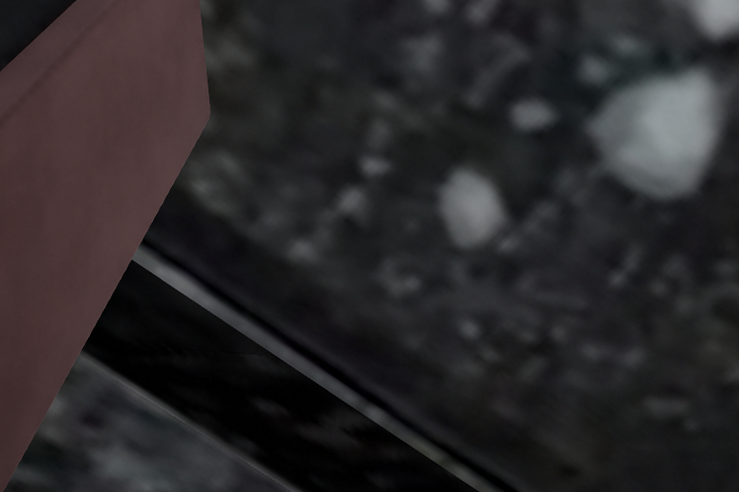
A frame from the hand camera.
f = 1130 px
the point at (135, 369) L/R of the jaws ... Left.
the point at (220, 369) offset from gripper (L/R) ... Left: 38 mm.
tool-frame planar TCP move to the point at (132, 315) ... Left: 49 mm, down: 49 mm.
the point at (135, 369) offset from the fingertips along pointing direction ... 10 mm.
